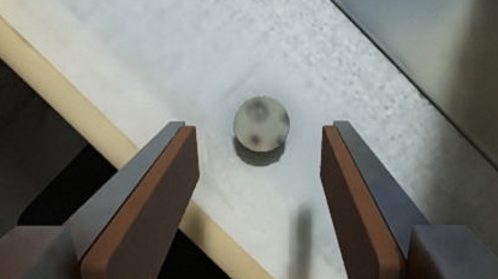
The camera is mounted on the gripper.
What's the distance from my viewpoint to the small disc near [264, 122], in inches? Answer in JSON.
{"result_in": 4.5}
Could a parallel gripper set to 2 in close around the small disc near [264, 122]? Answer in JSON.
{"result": true}
